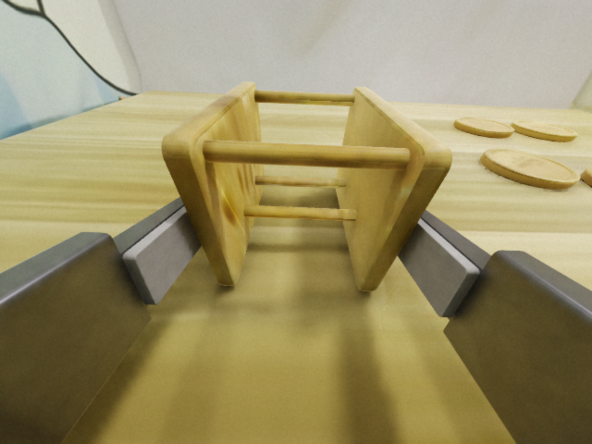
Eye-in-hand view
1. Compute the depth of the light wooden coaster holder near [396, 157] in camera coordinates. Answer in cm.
5.7 centimeters
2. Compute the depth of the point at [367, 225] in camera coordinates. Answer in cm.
8.8 centimeters
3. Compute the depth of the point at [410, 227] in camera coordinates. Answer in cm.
6.6 centimeters
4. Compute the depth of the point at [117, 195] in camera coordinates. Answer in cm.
15.0 centimeters
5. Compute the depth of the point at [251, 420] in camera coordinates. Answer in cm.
6.5 centimeters
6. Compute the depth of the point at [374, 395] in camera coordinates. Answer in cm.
7.0 centimeters
